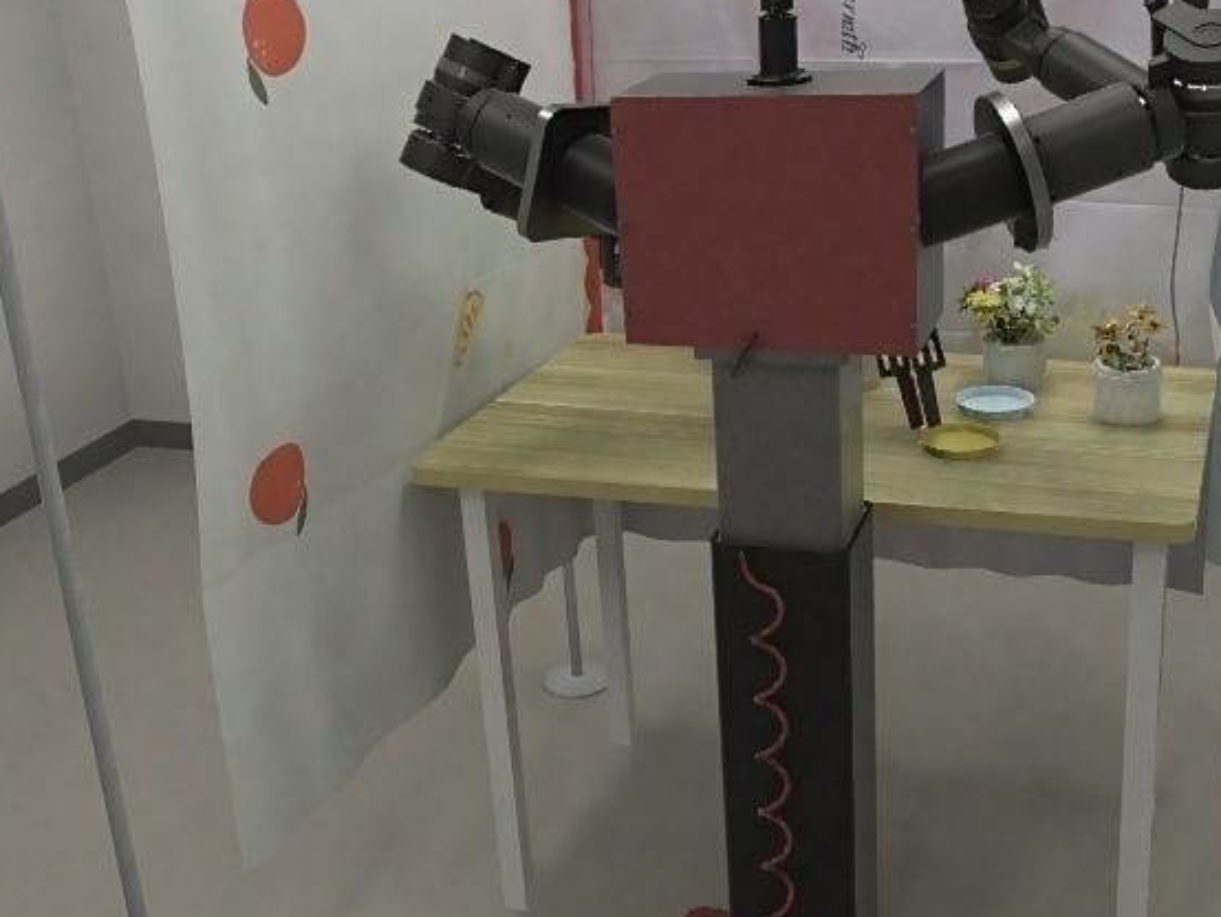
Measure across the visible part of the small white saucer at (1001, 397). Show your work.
Real size ≈ 10.4 cm
Edges: (957, 403), (1033, 403)
Size in the image = 1033 - 957 = 76 px
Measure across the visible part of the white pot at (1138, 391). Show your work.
Real size ≈ 8.9 cm
Edges: (1093, 372), (1163, 372)
Size in the image = 1163 - 1093 = 70 px
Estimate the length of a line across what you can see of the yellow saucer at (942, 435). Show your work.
Real size ≈ 10.6 cm
Edges: (919, 440), (1000, 440)
Size in the image = 1000 - 919 = 81 px
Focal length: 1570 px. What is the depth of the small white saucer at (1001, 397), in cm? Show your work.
Distance = focal length × real size / size in the image = 1570 × 10.4 / 76 = 214.8 cm
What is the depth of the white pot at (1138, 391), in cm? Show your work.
Distance = focal length × real size / size in the image = 1570 × 8.9 / 70 = 199.6 cm
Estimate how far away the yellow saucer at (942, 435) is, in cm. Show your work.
Distance = focal length × real size / size in the image = 1570 × 10.6 / 81 = 205.5 cm
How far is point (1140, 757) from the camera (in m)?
1.963
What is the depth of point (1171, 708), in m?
2.811
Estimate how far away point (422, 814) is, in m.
2.660
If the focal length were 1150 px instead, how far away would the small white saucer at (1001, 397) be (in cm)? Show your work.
Distance = focal length × real size / size in the image = 1150 × 10.4 / 76 = 157.4 cm
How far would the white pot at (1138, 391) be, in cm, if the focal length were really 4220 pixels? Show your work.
Distance = focal length × real size / size in the image = 4220 × 8.9 / 70 = 536.5 cm
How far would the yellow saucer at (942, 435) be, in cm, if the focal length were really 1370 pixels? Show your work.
Distance = focal length × real size / size in the image = 1370 × 10.6 / 81 = 179.3 cm
